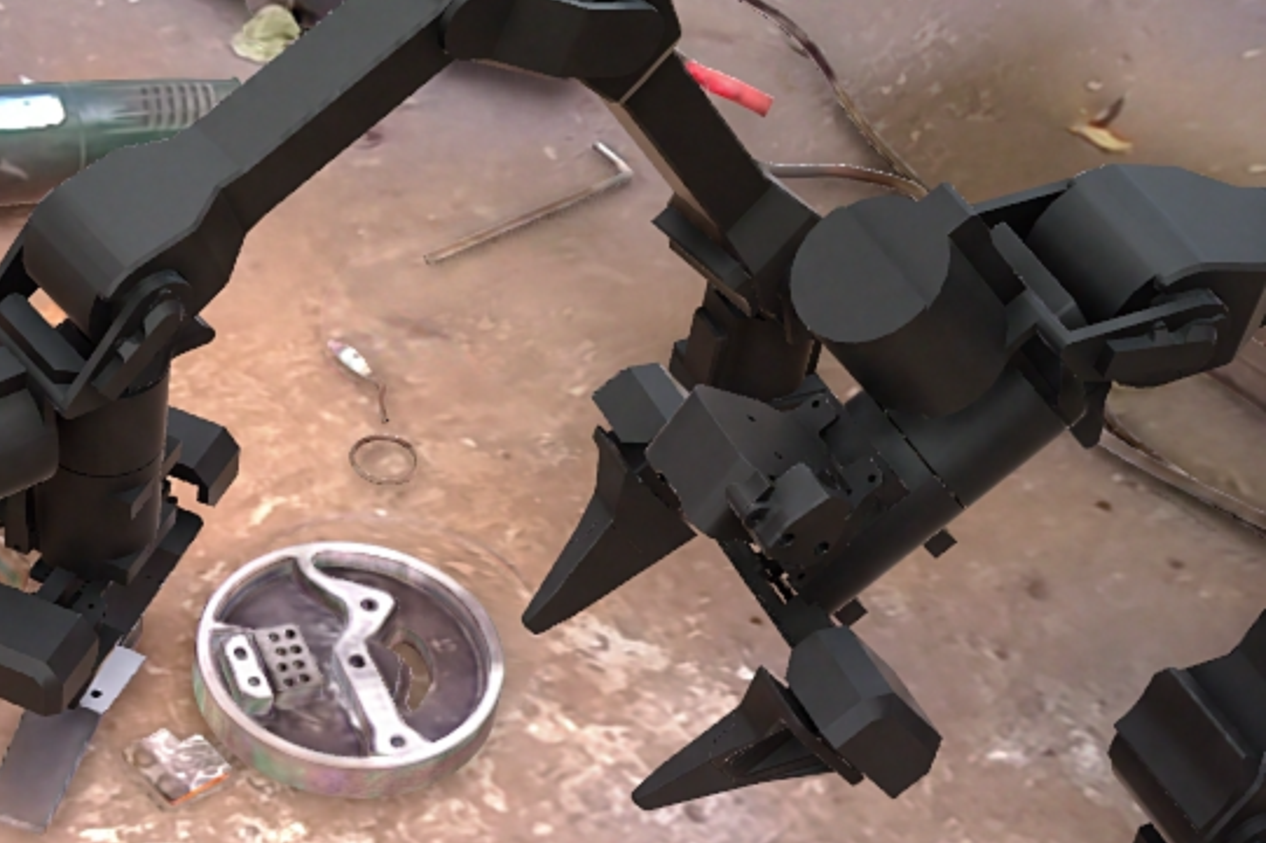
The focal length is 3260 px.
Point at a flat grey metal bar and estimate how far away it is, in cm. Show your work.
Location: (17, 787)
Opposite edges: (7, 748), (70, 779)
Apparent size = √((70 - 7)² + (779 - 748)²) = 70 px
Actual size ≈ 3.4 cm
Depth = focal length · actual size / apparent size = 3260 · 3.4 / 70 = 158.3 cm
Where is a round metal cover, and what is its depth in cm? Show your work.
Location: (326, 691)
Opposite edges: (196, 639), (500, 700)
Apparent size = √((500 - 196)² + (700 - 639)²) = 310 px
Actual size ≈ 14.8 cm
Depth = focal length · actual size / apparent size = 3260 · 14.8 / 310 = 155.6 cm
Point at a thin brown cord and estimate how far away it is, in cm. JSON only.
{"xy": [874, 141], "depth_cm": 194.1}
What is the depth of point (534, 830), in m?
1.525
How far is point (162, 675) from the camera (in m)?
1.572
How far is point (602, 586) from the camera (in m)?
1.232
